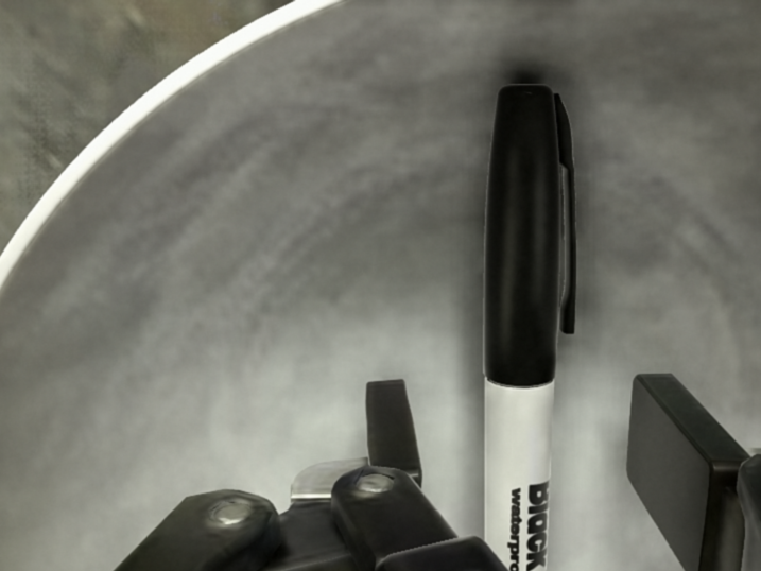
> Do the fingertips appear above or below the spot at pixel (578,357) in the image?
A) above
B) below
B
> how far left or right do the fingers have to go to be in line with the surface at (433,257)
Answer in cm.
Left by 1.4 cm
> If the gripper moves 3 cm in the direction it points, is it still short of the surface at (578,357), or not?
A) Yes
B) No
B
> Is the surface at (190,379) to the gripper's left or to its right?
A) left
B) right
A
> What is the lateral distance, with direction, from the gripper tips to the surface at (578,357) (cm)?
Right by 1.5 cm
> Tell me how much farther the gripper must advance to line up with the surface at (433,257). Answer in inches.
0.6 in
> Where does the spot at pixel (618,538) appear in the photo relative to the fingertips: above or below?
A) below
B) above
A
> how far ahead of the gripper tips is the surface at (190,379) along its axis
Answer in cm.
0.7 cm
